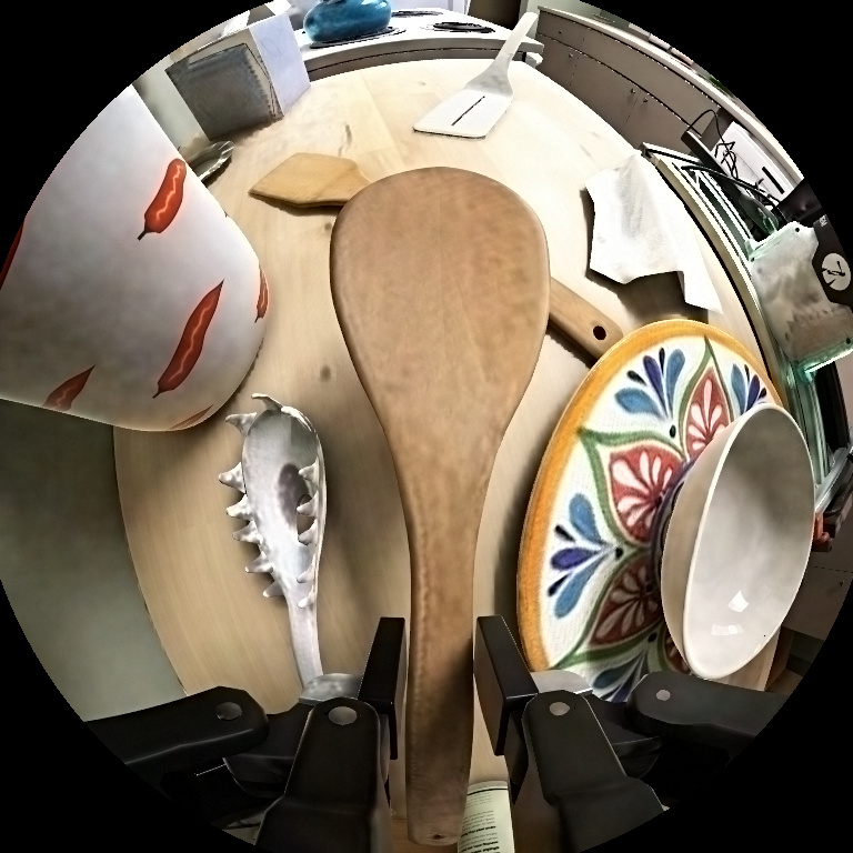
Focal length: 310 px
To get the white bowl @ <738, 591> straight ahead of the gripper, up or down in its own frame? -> Down.
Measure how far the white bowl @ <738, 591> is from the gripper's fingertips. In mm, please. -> 200 millimetres.
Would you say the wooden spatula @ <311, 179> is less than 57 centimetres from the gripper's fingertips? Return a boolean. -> True
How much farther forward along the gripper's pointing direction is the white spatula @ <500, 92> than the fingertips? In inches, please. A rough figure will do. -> 3 inches.
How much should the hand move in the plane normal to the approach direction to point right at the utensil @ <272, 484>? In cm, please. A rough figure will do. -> Left: 8 centimetres / up: 4 centimetres.
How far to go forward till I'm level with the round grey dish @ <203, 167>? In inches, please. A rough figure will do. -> 3 inches.
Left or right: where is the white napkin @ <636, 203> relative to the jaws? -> Right.
